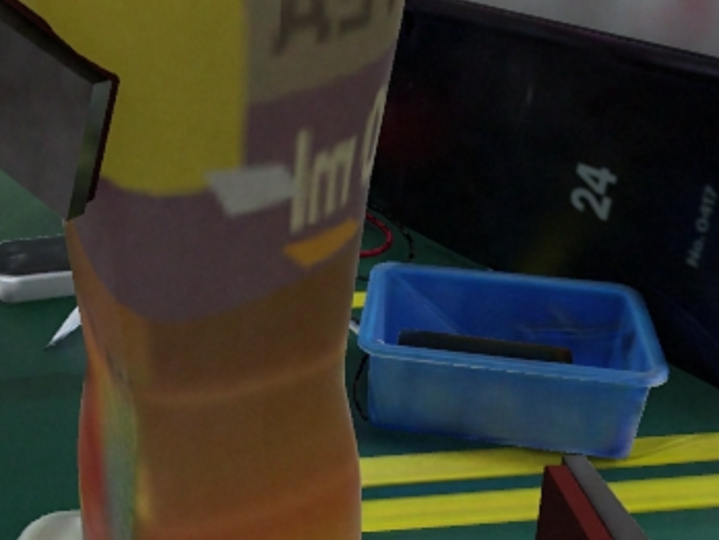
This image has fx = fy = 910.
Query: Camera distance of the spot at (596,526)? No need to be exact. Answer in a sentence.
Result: That's 13 cm.
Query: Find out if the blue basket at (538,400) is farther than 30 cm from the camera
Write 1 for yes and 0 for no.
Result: 1
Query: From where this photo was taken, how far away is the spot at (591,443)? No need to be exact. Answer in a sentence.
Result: It's 48 cm away.
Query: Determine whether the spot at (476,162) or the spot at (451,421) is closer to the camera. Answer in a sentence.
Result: It's the spot at (451,421).
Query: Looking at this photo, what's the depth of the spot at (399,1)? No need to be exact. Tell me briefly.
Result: Close to 15 cm.
